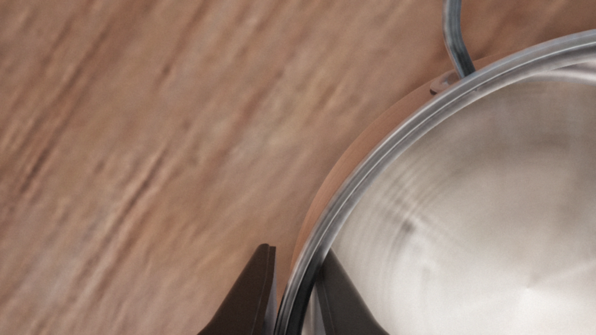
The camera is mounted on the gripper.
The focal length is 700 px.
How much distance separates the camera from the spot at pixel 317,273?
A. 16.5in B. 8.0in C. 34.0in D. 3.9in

D.

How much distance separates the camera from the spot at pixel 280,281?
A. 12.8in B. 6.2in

B.

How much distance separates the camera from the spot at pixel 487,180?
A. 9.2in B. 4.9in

B.

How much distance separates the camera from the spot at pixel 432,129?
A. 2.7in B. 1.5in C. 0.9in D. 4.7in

D.

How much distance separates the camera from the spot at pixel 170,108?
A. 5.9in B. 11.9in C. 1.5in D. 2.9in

A.

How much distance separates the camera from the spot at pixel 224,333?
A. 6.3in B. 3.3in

B.

